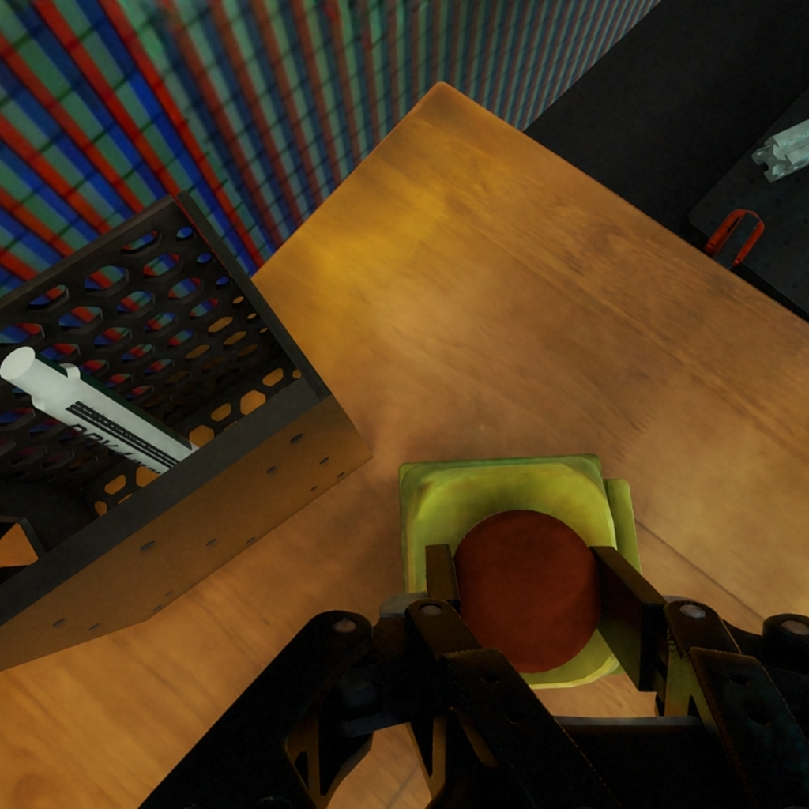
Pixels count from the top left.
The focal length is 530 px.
### What's the sideways correction so the jaws line up with the marker?
(1) left 13.9 centimeters (2) right 13.9 centimeters
1

### Along the approach direction, how far must the gripper still advance to reach the marker in centimeters?
0.8 centimeters.

